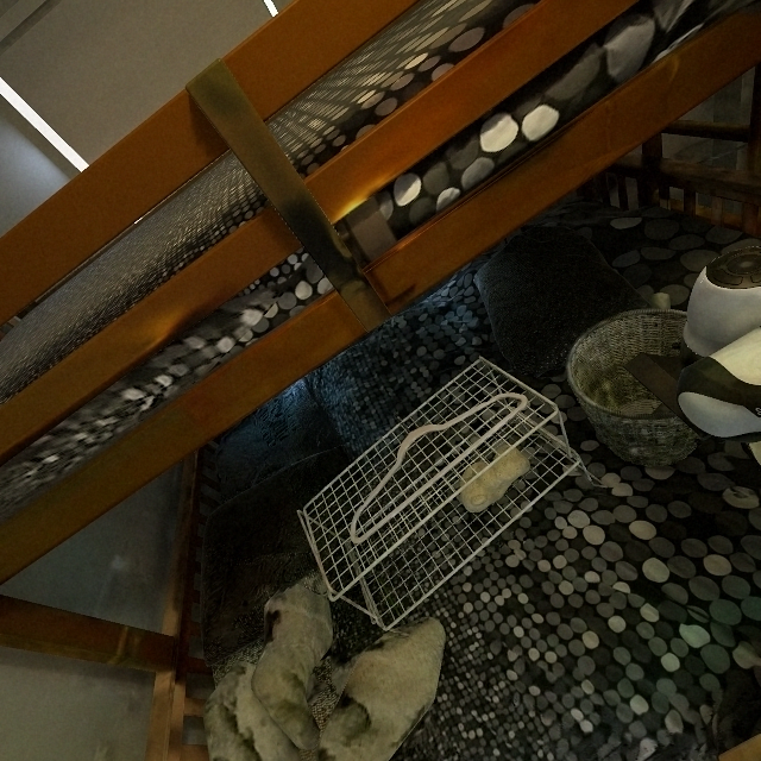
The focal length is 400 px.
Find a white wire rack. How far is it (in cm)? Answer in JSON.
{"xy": [555, 442], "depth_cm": 90.6}
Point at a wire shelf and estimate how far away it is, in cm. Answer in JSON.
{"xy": [527, 388], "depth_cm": 78.9}
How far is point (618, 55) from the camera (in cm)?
56.0
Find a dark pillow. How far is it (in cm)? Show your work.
Pixel: (520, 281)
Edges: (493, 331), (603, 257)
Size in the image = √((603 - 493)² + (331 - 257)²) = 133 px
Real size ≈ 40.7 cm
Distance = focal length × real size / size in the image = 400 × 40.7 / 133 = 122.4 cm
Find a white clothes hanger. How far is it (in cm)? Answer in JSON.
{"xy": [524, 400], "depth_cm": 77.8}
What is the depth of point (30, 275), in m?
0.500
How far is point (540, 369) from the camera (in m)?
1.187
